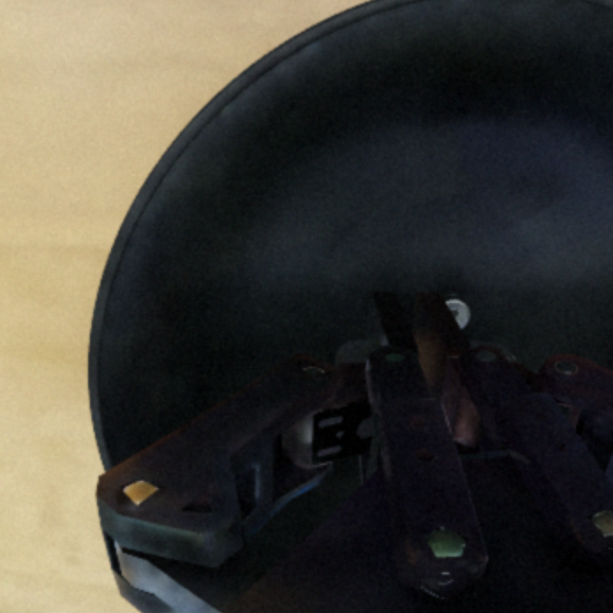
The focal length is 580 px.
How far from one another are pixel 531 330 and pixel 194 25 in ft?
0.501

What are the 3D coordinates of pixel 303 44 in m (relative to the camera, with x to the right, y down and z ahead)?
(0.000, -0.044, 0.091)

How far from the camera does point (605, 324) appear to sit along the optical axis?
182 mm

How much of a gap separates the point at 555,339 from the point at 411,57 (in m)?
0.110

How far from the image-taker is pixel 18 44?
164mm

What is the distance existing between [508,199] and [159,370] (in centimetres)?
11.8

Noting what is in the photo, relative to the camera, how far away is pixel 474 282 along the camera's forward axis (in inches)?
7.39

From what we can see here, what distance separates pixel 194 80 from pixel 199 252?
5.9cm

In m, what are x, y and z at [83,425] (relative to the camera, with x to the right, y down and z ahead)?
(-0.083, 0.047, 0.204)

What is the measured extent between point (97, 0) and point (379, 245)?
0.406 ft

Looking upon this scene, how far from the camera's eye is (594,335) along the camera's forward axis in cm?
18.4

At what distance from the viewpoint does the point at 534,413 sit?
9.9 centimetres

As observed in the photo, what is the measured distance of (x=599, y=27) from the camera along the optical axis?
0.100 meters

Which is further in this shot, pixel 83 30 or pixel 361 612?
pixel 83 30

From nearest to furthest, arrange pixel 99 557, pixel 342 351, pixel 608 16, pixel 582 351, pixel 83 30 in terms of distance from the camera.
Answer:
pixel 608 16 → pixel 342 351 → pixel 83 30 → pixel 582 351 → pixel 99 557

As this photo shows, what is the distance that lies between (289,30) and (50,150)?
0.089m

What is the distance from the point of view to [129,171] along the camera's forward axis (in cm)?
17.9

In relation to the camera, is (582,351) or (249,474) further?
(582,351)

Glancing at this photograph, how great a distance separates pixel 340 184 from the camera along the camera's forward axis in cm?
16.8

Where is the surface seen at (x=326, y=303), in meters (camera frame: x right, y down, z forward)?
(0.007, -0.001, 0.188)

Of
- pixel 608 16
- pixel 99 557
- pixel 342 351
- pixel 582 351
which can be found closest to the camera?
pixel 608 16

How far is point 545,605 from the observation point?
0.068m

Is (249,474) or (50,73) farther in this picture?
(50,73)
